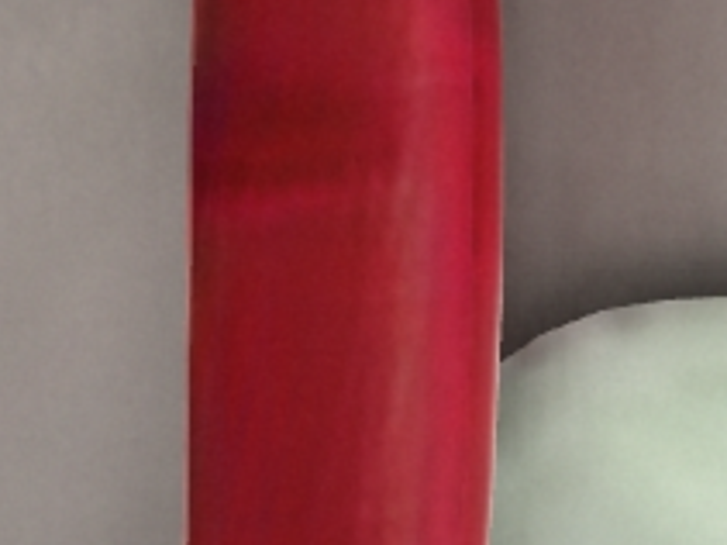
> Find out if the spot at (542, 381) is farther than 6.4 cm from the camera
Yes.
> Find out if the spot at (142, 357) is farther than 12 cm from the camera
Yes.
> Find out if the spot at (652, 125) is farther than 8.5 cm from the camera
Yes.
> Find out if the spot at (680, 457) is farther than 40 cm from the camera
No.
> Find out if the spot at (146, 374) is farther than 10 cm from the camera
Yes.
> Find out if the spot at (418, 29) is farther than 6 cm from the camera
Yes.
